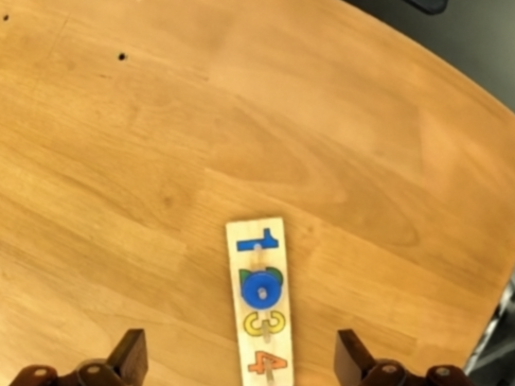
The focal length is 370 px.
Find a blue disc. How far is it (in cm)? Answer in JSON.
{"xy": [251, 286], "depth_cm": 34.8}
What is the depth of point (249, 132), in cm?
34.9
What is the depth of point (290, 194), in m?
0.359
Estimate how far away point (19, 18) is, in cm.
32.1
